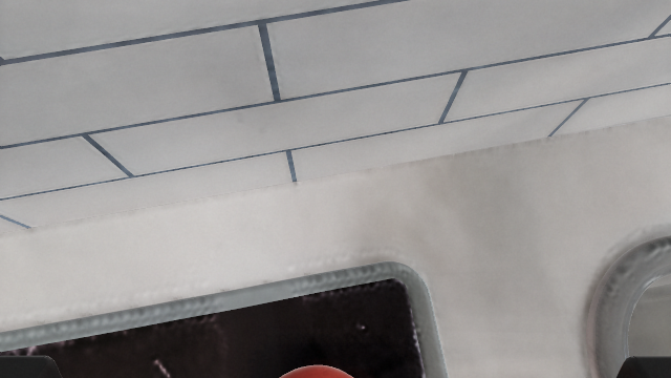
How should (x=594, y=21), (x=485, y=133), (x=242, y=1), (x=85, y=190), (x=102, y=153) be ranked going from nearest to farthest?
(x=242, y=1) < (x=594, y=21) < (x=102, y=153) < (x=85, y=190) < (x=485, y=133)

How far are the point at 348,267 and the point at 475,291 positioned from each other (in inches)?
1.83

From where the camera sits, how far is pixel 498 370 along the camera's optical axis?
7.86 inches

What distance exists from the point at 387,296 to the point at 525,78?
0.09 m

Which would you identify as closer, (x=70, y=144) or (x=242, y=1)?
(x=242, y=1)

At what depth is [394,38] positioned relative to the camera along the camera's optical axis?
12.8cm

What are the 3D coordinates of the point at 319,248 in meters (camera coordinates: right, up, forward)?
(-0.006, -0.022, 0.210)

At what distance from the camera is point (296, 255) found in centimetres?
21.0

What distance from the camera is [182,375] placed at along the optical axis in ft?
0.64

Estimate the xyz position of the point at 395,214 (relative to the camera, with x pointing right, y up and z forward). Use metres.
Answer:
(0.023, -0.010, 0.214)

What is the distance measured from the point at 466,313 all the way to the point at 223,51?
0.13 metres

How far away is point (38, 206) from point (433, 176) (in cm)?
13.9

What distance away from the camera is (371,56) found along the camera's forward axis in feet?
0.44

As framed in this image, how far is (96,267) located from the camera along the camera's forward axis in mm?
207

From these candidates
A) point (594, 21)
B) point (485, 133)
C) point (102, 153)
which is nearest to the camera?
point (594, 21)

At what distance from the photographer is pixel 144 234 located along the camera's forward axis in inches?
8.30

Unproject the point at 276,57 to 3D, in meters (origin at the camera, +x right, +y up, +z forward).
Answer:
(-0.013, 0.029, 0.126)

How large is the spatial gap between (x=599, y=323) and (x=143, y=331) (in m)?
0.16

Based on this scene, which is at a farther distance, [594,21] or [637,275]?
[637,275]

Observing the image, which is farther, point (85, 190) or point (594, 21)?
point (85, 190)

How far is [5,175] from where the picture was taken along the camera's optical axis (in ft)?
0.53

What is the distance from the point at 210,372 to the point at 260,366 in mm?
17

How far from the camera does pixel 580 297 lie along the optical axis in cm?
20.7
